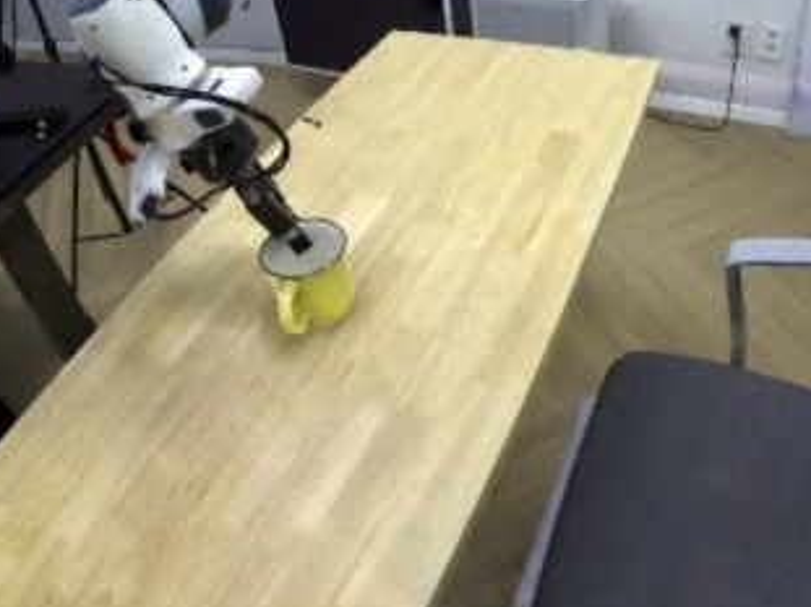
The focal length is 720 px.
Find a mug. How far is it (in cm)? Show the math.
Position in the image: (322, 298)
Edges: (274, 284), (346, 260)
Span in the image = sqrt((346 - 274)^2 + (284 - 260)^2) = 76 px
Physical span ≈ 8.1 cm
Depth = focal length * physical span / span in the image = 720 * 8.1 / 76 = 76.7 cm
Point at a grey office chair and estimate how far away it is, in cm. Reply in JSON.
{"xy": [710, 605], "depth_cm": 68.9}
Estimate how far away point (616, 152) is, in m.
0.977
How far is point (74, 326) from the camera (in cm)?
112.5
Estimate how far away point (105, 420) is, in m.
0.703
